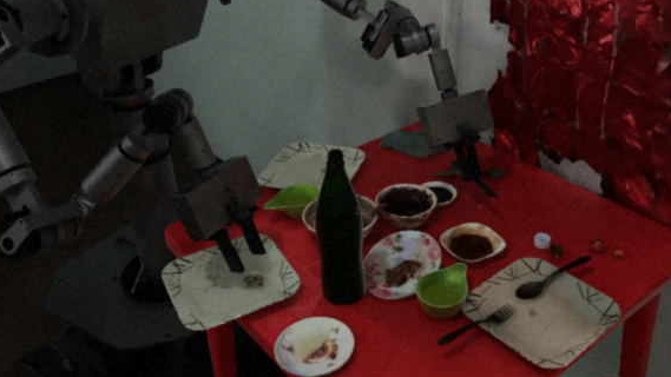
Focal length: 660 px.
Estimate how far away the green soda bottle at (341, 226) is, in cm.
110.9
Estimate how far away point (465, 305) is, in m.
1.101
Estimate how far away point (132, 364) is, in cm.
173.7
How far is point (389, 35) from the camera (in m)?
1.574
